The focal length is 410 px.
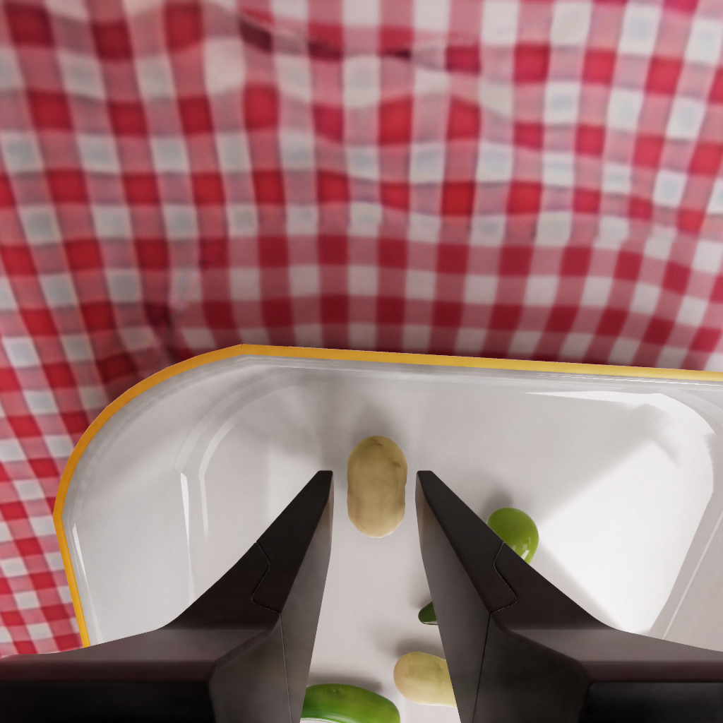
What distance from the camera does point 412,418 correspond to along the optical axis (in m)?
0.118

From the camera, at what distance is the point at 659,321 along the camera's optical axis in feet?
0.380

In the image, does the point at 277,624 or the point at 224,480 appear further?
the point at 224,480

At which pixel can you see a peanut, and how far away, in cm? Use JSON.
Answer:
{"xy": [377, 507], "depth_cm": 10.9}

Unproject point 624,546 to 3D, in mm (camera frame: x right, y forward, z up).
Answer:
(88, 138, -62)

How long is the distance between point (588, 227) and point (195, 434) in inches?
4.58

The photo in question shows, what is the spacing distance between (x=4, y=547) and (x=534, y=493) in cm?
17.4

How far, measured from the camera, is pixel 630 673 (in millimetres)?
42

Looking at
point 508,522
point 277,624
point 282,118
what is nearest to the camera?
point 277,624

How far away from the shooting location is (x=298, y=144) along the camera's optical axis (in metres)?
0.093

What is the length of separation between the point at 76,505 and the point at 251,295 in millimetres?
61

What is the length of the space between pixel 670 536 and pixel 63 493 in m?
0.176

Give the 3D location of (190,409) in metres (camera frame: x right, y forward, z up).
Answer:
(-0.043, 0.104, -0.012)

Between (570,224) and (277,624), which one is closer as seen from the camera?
(277,624)

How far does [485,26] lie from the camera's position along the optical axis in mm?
91

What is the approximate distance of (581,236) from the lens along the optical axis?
0.335 ft

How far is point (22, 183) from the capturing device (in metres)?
0.092

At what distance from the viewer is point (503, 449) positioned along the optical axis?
0.123m
